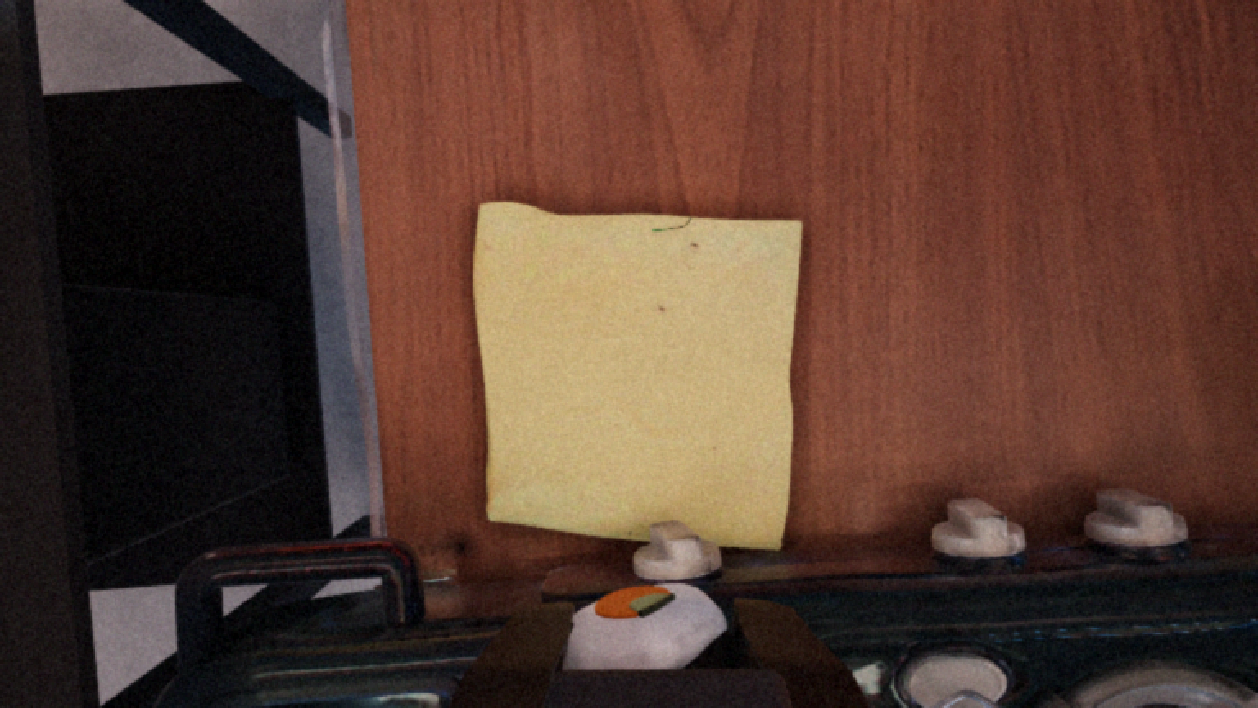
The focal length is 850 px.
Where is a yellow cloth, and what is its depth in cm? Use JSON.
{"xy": [700, 422], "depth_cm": 26.8}
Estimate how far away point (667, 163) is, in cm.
27.4
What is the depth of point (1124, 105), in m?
0.275
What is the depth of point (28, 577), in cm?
28.2
